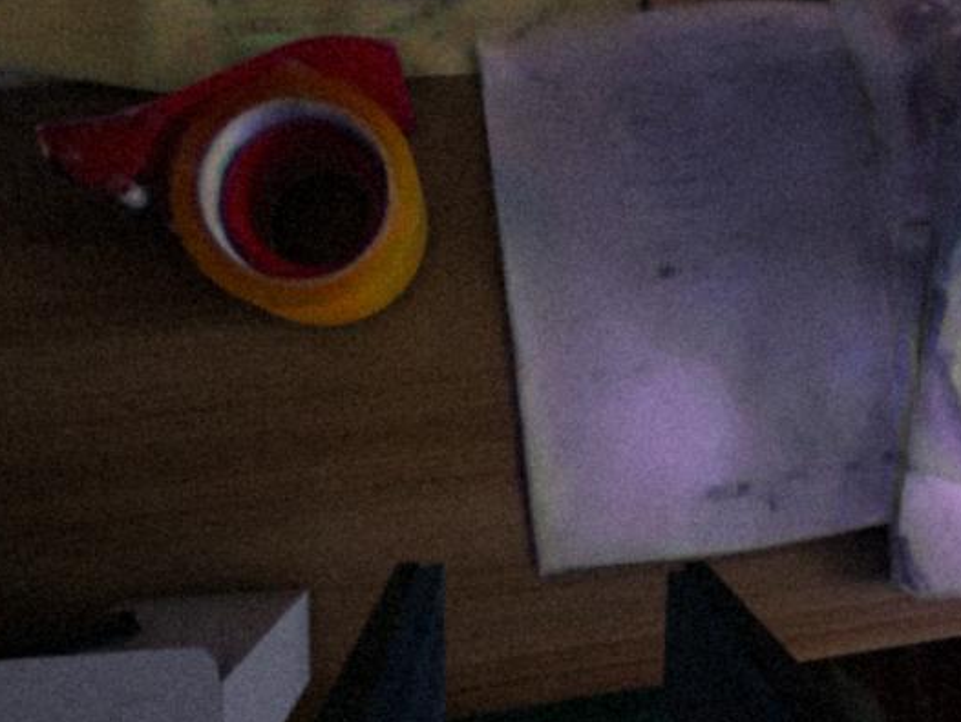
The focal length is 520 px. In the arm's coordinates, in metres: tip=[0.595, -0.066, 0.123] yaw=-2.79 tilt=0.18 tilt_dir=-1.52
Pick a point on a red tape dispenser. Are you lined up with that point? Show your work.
Red tape dispenser: at (276, 134)
Where the gripper would land: (497, 470)
Gap right in the image ≈ -0.113 m
Gap up in the image ≈ 0.174 m
Image right, in the arm's axes = (cos(yaw), sin(yaw)) = (cos(-2.79), sin(-2.79)) = (-0.939, -0.344)
Image up, in the arm's axes = (-sin(yaw), cos(yaw)) = (0.344, -0.939)
Move = gap right × image right + gap up × image up = -0.113 × (-0.939, -0.344) + 0.174 × (0.344, -0.939) = (0.166, -0.125) m
New position = tip + move = (0.595, -0.066) + (0.166, -0.125) = (0.761, -0.191) m
Length of the move = √(0.166² + (-0.125)²) = 0.208 m
Lined up (within 0.02 m)? 0.208 ≥ 0.02, so no
